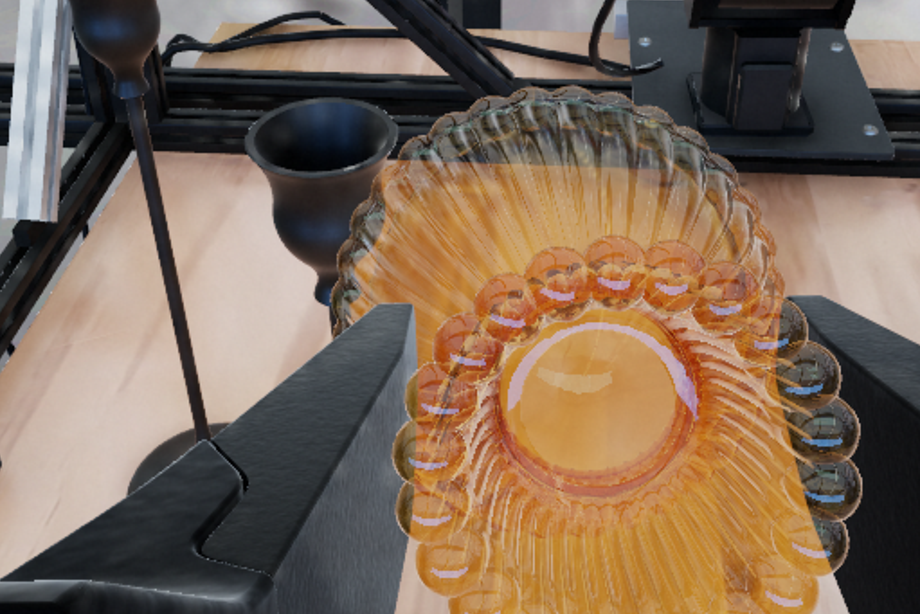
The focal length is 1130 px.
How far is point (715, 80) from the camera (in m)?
0.634
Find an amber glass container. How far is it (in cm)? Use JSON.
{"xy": [607, 478], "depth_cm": 11.4}
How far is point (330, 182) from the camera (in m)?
0.234
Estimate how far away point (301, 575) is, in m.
0.068
